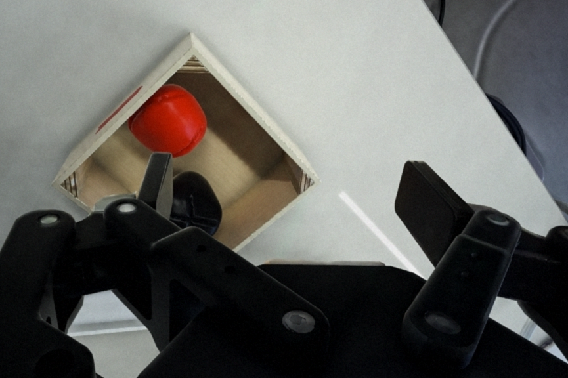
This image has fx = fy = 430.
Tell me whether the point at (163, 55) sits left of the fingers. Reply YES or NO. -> YES
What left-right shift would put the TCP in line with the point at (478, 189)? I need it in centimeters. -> 22.0 centimeters to the right
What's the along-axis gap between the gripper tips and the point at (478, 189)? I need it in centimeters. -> Approximately 18.4 centimeters
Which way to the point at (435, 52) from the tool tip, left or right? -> Right
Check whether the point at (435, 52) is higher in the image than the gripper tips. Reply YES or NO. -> YES
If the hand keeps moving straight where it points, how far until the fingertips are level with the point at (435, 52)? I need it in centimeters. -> Approximately 18.2 centimeters
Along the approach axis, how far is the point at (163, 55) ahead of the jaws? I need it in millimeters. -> Approximately 168 millimeters
